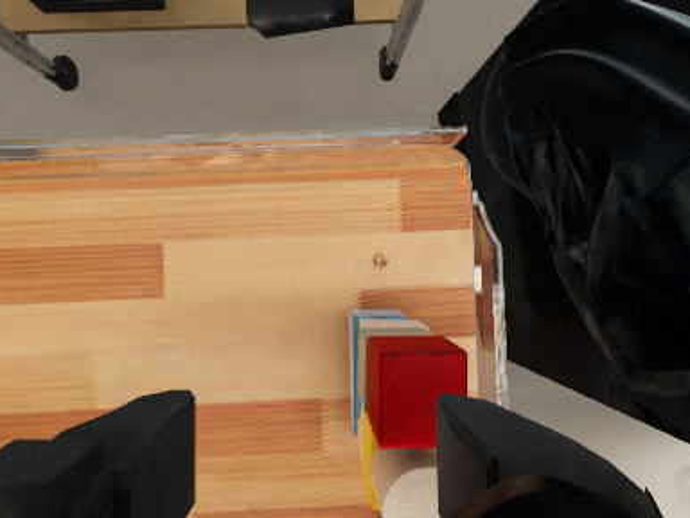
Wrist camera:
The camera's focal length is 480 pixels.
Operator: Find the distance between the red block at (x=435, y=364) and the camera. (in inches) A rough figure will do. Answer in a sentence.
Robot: In this image, the depth of the red block at (x=435, y=364) is roughly 6 in.
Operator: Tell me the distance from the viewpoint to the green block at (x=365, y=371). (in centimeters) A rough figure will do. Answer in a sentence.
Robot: From the lens, the green block at (x=365, y=371) is about 18 cm away.
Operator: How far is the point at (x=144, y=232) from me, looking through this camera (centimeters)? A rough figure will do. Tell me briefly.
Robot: The point at (x=144, y=232) sits 26 cm from the camera.
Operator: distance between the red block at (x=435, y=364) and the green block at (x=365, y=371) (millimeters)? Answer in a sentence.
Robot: As the crow flies, the red block at (x=435, y=364) to the green block at (x=365, y=371) is 36 mm.
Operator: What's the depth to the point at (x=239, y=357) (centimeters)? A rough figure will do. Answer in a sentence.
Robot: From where the picture was taken, the point at (x=239, y=357) is about 26 cm away.
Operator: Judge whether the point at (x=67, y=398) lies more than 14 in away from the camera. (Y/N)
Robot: N
